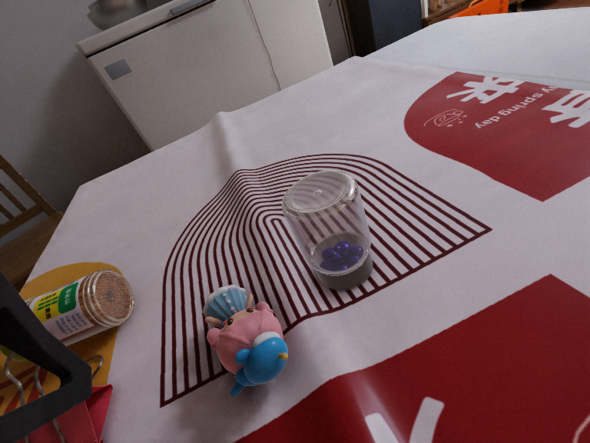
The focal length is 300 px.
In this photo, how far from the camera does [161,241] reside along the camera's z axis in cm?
29.4

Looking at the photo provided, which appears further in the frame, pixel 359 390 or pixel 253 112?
pixel 253 112

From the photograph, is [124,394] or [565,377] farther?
[124,394]

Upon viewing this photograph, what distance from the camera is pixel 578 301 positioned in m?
0.13

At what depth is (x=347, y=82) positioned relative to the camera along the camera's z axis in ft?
1.52

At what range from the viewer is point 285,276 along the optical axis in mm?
190

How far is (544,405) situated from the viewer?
0.11 m

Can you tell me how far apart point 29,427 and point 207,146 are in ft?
1.32

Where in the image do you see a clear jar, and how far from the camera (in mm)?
[329, 218], 139 mm

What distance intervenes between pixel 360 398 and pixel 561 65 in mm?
365

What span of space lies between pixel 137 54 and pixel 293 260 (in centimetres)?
194.0

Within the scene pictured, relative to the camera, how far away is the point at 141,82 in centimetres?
172.3

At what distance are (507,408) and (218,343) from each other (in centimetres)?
12.5

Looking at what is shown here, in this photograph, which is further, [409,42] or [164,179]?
[409,42]

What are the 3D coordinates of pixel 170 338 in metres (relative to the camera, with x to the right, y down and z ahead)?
(-0.082, 0.078, 0.197)

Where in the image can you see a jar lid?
(345, 281)

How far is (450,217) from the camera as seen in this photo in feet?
0.64

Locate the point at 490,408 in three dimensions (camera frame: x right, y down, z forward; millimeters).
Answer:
(76, 73, 116)

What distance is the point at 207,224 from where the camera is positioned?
28.8 cm
